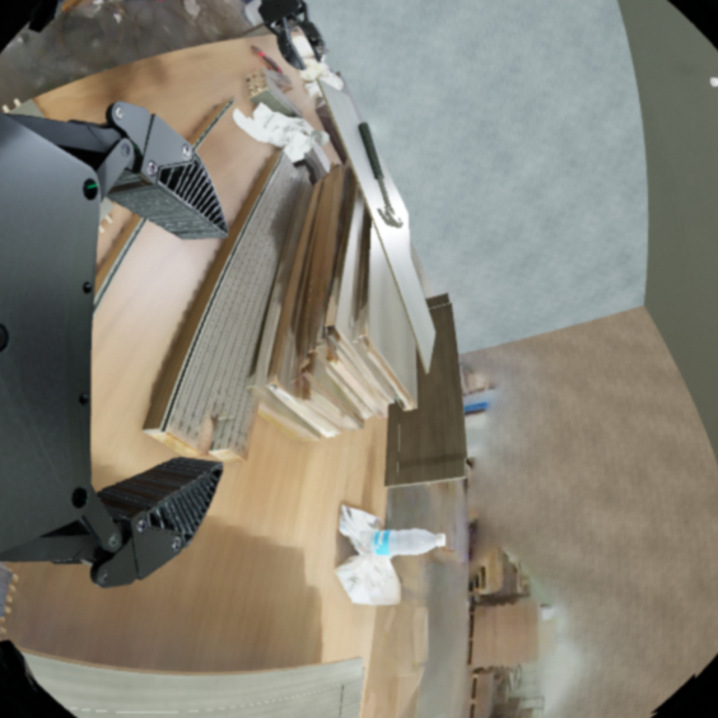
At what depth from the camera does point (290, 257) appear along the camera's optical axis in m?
0.775

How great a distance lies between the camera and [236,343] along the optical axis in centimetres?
58.9

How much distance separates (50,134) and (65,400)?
0.066 meters

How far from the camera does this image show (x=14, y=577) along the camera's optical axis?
201 millimetres

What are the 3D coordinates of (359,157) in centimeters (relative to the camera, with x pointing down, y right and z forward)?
(-41.5, 0.3, 71.3)

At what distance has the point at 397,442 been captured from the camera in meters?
1.200

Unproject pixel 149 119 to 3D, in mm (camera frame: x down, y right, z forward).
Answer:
(-78, -70, 95)

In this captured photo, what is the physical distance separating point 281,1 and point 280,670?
1042 millimetres

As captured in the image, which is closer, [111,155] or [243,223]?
[111,155]

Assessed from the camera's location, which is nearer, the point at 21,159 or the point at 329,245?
the point at 21,159

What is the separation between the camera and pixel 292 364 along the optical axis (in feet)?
2.111

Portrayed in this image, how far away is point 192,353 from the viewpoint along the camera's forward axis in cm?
49.3

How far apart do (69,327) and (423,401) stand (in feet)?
4.038

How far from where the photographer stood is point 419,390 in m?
1.290

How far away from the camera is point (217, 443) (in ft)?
1.753

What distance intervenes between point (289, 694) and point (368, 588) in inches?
18.04

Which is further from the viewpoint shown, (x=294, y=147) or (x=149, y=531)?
(x=294, y=147)
